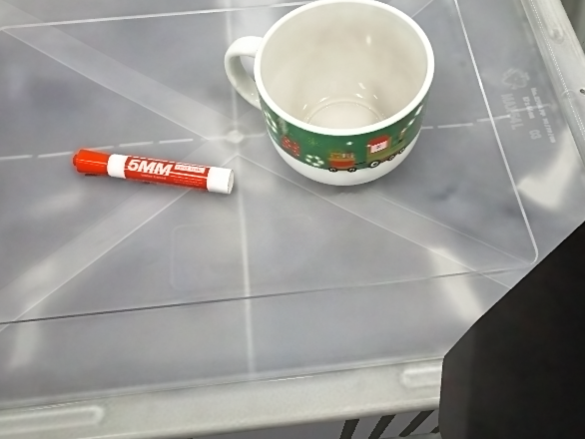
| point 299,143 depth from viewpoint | 427 millimetres |
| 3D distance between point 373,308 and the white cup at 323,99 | 178 millimetres |
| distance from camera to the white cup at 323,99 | 518 millimetres |
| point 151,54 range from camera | 559 millimetres |
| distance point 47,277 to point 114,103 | 160 millimetres |
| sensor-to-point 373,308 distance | 436 millimetres |
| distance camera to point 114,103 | 536 millimetres |
